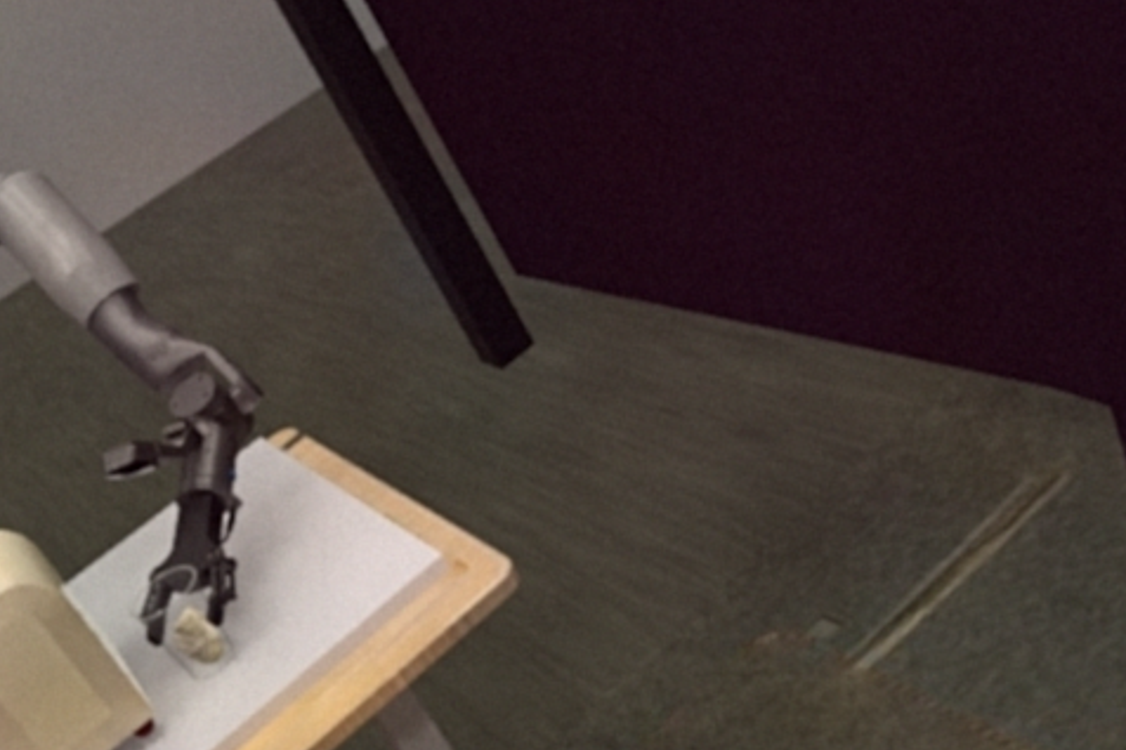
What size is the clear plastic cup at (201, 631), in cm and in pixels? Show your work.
Real size ≈ 10.9 cm
Endpoints: (151, 581), (230, 660)
Size in pixels = √((230 − 151)² + (660 − 581)²) = 112 px
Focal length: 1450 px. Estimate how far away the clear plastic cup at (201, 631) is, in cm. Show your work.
Distance = focal length × real size ÷ size in pixels = 1450 × 10.9 ÷ 112 = 141.1 cm
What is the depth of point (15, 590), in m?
1.275
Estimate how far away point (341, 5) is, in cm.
297.4
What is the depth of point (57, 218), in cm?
162.6
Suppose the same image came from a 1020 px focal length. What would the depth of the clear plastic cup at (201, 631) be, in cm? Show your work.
Distance = focal length × real size ÷ size in pixels = 1020 × 10.9 ÷ 112 = 99.3 cm
